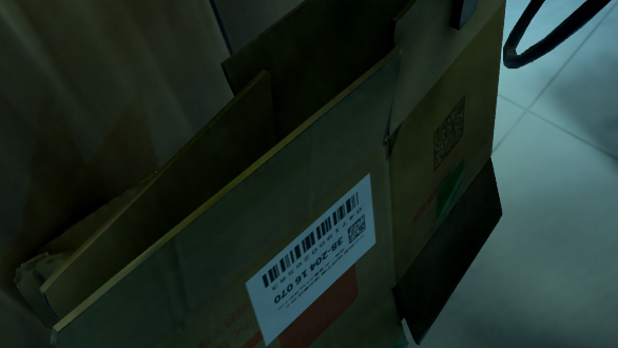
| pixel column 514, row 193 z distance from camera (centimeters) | 90.3 |
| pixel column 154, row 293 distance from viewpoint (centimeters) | 32.8 |
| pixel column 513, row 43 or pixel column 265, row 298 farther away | pixel column 265, row 298 |
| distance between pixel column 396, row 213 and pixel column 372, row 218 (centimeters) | 2.8 |
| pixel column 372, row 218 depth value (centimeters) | 47.0 |
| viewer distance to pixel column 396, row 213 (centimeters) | 49.2 |
